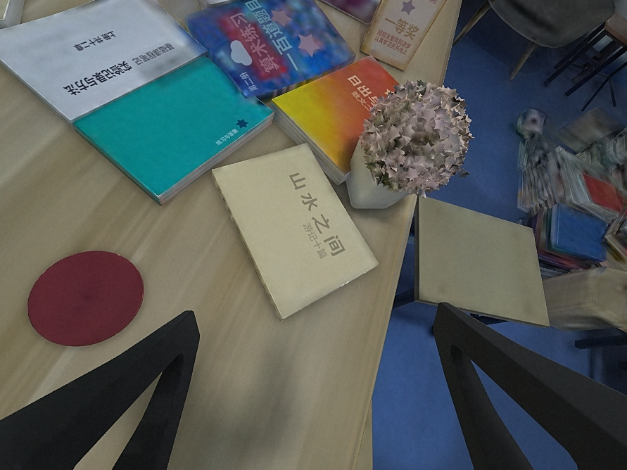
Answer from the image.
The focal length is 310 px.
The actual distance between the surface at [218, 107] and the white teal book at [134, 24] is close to 16.0 cm.
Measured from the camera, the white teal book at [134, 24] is 41.7 cm away.
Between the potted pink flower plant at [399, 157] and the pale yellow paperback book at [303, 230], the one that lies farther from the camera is the pale yellow paperback book.
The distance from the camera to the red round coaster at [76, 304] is 29.1 cm.
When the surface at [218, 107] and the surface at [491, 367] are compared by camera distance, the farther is the surface at [218, 107].
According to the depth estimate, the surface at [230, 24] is 45.8 cm from the camera.
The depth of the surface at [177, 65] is 41.1 cm.
